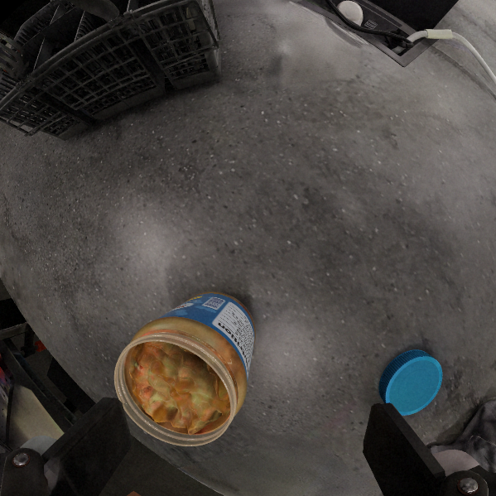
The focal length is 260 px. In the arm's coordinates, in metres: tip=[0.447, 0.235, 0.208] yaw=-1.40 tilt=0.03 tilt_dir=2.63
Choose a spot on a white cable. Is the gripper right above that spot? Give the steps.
White cable: at (414, 38)
Going straight down, the gripper lands at: (260, 318)
Gap right in the picture ≈ 0.195 m
Gap up in the picture ≈ 0.353 m
Picture right, in the arm's axes = (cos(yaw), sin(yaw)) = (cos(-1.40), sin(-1.40)) = (0.170, -0.985)
Picture up, in the arm's axes = (-sin(yaw), cos(yaw)) = (0.985, 0.170)
Move = gap right * picture right + gap up * picture up = 0.195 * (0.170, -0.985) + 0.353 * (0.985, 0.170) = (0.381, -0.132) m
Target = tip + move = (0.447, 0.235) + (0.381, -0.132) = (0.828, 0.103) m
Length of the move = sqrt(0.381^2 + (-0.132)^2) = 0.403 m
Lined up (within 0.02 m)? 0.403 >= 0.02, so no
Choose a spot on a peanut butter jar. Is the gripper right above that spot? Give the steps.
Peanut butter jar: at (173, 378)
Going straight down, the gripper lands at: (260, 318)
Gap right in the picture ≈ -0.044 m
Gap up in the picture ≈ -0.009 m
Picture right, in the arm's axes = (cos(yaw), sin(yaw)) = (cos(-1.40), sin(-1.40)) = (0.170, -0.985)
Picture up, in the arm's axes = (-sin(yaw), cos(yaw)) = (0.985, 0.170)
Move = gap right * picture right + gap up * picture up = -0.044 * (0.170, -0.985) + (-0.009) * (0.985, 0.170) = (-0.016, 0.042) m
Target = tip + move = (0.447, 0.235) + (-0.016, 0.042) = (0.431, 0.277) m
Length of the move = sqrt((-0.016)^2 + 0.042^2) = 0.045 m
Lined up (within 0.02 m)? 0.045 >= 0.02, so no
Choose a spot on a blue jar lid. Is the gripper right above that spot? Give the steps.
Blue jar lid: at (403, 377)
Going straight down, the gripper lands at: (260, 318)
Gap right in the picture ≈ 0.143 m
Gap up in the picture ≈ -0.059 m
Picture right, in the arm's axes = (cos(yaw), sin(yaw)) = (cos(-1.40), sin(-1.40)) = (0.170, -0.985)
Picture up, in the arm's axes = (-sin(yaw), cos(yaw)) = (0.985, 0.170)
Move = gap right * picture right + gap up * picture up = 0.143 * (0.170, -0.985) + (-0.059) * (0.985, 0.170) = (-0.034, -0.151) m
Target = tip + move = (0.447, 0.235) + (-0.034, -0.151) = (0.413, 0.084) m
Length of the move = sqrt((-0.034)^2 + (-0.151)^2) = 0.155 m
Lined up (within 0.02 m)? 0.155 >= 0.02, so no
